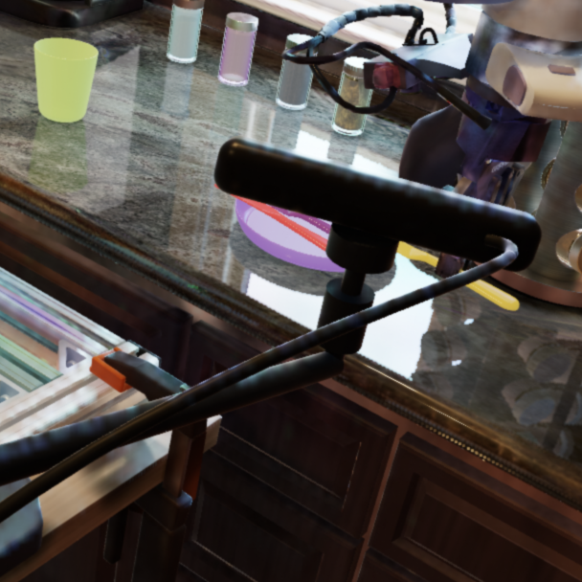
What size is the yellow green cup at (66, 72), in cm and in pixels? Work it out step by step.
Actual size ≈ 10.5 cm
Endpoints: (66, 38), (66, 122)
Size in pixels = 122 - 38 = 84 px
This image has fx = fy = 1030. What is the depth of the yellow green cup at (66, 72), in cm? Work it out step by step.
Distance from the camera = focal length * actual size / size in pixels = 1030 * 10.5 / 84 = 128.8 cm
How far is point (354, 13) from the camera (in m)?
0.85
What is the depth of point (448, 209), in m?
0.53
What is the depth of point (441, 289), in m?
0.45
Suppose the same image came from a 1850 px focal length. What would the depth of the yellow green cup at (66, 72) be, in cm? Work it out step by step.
Distance from the camera = focal length * actual size / size in pixels = 1850 * 10.5 / 84 = 231.2 cm
